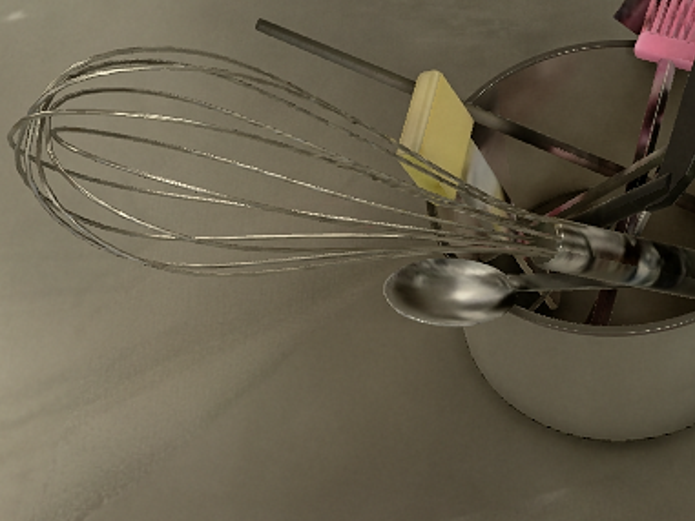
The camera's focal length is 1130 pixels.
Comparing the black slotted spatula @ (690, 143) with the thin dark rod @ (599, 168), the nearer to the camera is the black slotted spatula.
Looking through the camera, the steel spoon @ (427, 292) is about 43.6 centimeters away.
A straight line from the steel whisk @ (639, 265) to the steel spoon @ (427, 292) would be 10.0 centimeters long.
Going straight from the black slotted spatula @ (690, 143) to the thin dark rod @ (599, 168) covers 10.0 centimeters.
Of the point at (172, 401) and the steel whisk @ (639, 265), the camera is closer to the steel whisk @ (639, 265).
